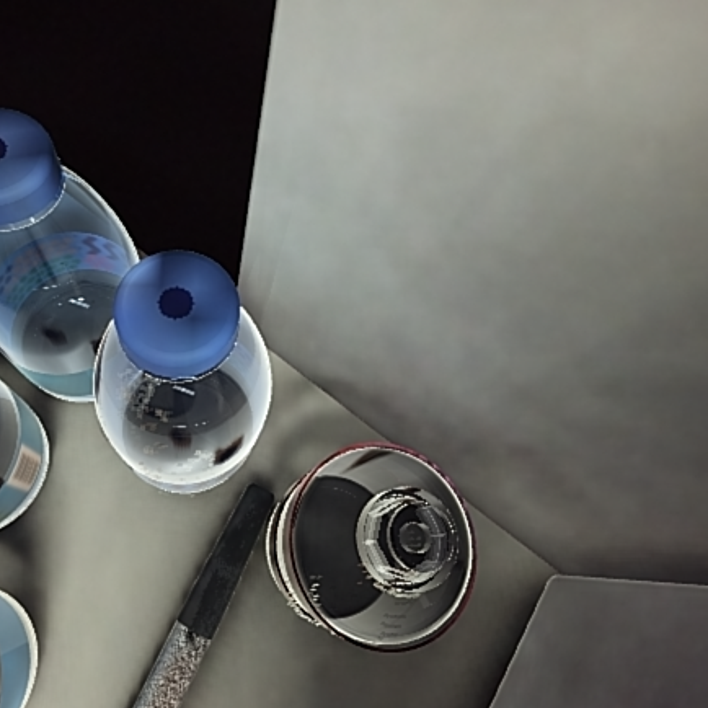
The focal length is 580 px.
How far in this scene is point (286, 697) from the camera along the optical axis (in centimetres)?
26.3

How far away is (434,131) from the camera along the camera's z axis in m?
0.130

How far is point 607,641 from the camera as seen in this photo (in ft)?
0.750

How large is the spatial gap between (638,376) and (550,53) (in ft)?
0.295

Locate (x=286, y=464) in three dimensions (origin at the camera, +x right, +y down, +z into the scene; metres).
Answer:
(-0.035, 0.053, 0.292)

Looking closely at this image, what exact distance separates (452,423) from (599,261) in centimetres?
12.4

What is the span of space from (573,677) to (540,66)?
21.5cm

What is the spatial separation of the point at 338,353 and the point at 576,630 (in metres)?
0.141

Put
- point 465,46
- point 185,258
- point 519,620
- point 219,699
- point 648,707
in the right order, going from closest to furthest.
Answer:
point 465,46 → point 185,258 → point 648,707 → point 219,699 → point 519,620

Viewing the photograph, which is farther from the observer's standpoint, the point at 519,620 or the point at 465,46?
the point at 519,620

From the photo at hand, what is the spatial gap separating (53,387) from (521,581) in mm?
238

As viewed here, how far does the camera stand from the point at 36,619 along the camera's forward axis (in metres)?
0.246

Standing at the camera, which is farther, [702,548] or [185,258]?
[702,548]

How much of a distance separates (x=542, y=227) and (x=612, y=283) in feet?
0.066

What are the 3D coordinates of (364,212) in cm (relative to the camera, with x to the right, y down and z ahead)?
(0.3, -4.2, 16.9)

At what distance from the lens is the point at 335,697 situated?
26.8cm

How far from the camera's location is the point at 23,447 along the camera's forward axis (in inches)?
8.47

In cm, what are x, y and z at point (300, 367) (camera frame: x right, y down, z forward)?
(-2.9, 0.6, 30.4)

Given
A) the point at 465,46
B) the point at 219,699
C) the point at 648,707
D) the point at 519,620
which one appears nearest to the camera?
the point at 465,46

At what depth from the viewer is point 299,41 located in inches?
5.10

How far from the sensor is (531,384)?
0.191 meters

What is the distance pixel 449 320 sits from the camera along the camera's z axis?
0.619 ft
